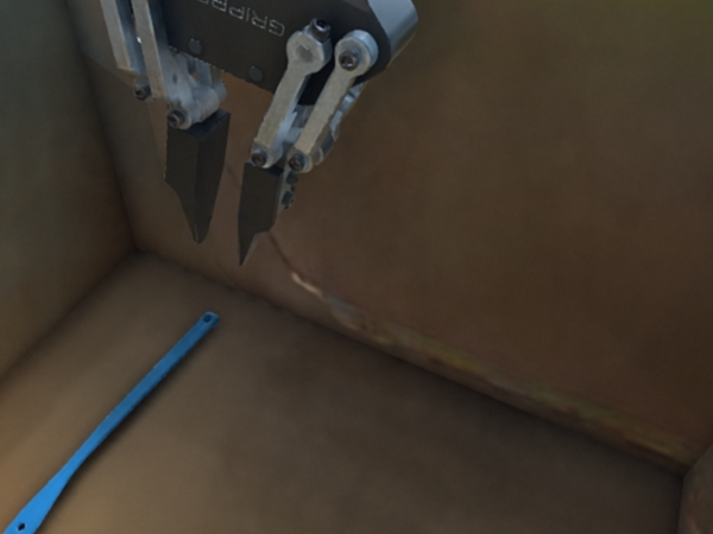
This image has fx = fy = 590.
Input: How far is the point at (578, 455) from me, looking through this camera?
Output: 294 mm
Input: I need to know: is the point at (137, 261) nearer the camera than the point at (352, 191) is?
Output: no
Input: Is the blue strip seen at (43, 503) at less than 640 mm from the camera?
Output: yes
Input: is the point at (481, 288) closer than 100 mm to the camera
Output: no
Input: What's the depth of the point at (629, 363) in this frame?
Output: 261 mm
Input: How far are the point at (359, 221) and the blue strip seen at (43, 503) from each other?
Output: 185 mm
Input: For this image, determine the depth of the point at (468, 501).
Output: 276 mm
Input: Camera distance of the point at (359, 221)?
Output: 276 mm
